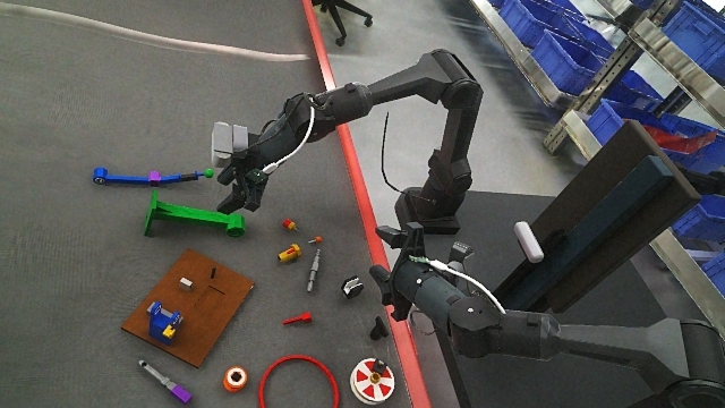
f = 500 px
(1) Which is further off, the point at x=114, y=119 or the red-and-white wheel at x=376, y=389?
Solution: point at x=114, y=119
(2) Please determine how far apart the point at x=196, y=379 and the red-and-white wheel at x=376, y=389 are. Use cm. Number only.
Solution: 28.4
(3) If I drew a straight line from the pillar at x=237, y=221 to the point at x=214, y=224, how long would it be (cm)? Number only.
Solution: 4.1
